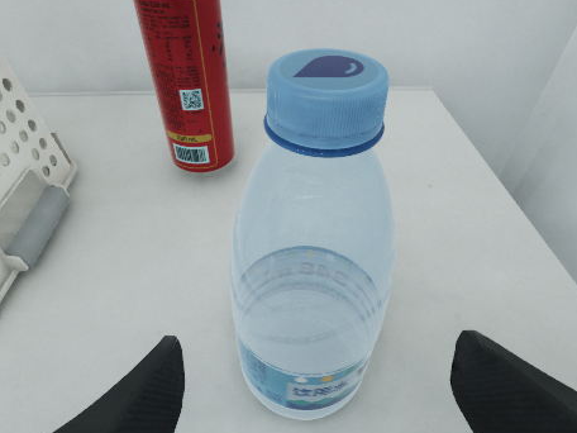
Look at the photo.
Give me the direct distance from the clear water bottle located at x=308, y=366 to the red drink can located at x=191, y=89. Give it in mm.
211 millimetres

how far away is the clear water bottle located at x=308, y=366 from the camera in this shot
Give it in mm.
135 millimetres

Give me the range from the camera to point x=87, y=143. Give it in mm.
363 millimetres

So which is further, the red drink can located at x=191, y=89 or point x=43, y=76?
point x=43, y=76

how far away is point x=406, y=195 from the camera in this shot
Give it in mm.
313 millimetres

